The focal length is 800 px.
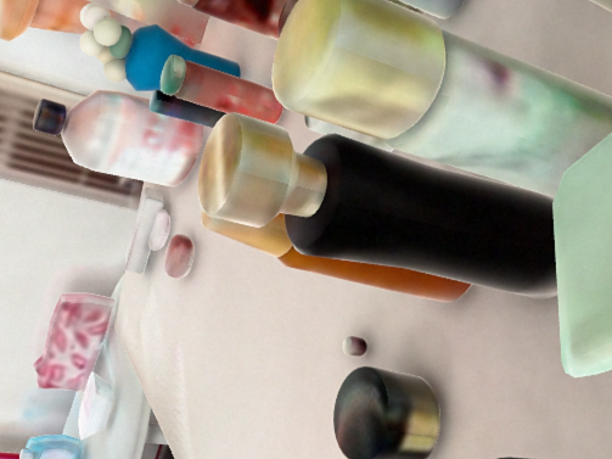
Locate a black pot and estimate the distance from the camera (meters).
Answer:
(376,404), 0.389 meters

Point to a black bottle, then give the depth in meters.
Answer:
(438, 213), 0.307 meters

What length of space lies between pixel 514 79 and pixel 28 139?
80.0 centimetres

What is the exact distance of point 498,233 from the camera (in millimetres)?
320

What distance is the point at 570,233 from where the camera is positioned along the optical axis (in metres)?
0.219

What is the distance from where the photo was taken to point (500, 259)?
0.325 meters

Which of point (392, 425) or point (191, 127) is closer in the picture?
point (392, 425)

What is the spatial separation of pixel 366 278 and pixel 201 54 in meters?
0.416

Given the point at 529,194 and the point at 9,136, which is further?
the point at 9,136

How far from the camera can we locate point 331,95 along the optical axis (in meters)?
0.228

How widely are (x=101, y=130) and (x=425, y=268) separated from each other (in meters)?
0.511

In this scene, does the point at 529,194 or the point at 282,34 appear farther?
the point at 529,194

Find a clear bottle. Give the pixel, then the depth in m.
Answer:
(106, 121), 0.760 m

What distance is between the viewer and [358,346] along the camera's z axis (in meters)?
0.465

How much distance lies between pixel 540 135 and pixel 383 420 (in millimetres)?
179

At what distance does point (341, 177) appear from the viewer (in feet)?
0.946

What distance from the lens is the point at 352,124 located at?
24.2 cm

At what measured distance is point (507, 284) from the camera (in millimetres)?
338

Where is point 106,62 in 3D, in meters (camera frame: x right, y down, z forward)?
(-0.176, -0.147, 0.710)

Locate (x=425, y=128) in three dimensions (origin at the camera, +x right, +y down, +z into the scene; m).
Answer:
(0.036, -0.030, 0.243)
